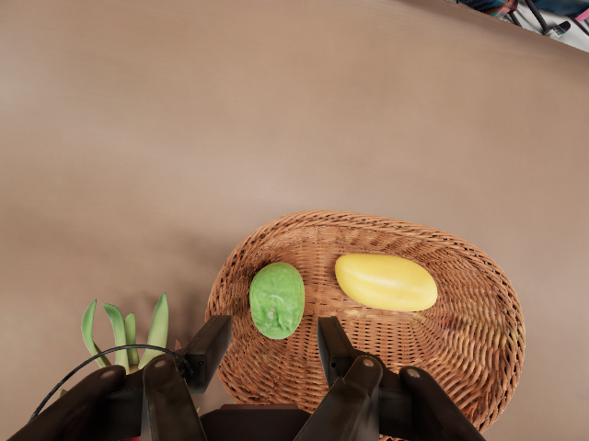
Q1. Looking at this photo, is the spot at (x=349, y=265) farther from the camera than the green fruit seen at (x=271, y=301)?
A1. yes

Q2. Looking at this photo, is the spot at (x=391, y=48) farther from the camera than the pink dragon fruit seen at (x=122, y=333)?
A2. yes

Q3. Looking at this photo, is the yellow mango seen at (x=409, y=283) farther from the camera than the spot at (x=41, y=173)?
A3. no

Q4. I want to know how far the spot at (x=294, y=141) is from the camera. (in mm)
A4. 280 millimeters

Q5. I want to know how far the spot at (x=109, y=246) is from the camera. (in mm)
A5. 266 millimeters

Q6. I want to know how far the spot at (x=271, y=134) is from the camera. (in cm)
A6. 28.0 centimeters

